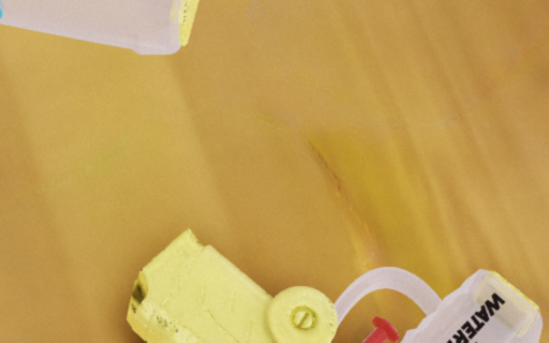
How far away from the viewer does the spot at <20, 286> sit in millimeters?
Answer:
620
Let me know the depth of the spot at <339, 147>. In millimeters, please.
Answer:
653
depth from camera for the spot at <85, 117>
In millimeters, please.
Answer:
653
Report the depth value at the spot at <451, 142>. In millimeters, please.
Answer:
657
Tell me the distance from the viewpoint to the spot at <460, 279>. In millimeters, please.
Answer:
631
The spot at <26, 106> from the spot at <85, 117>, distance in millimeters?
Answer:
20
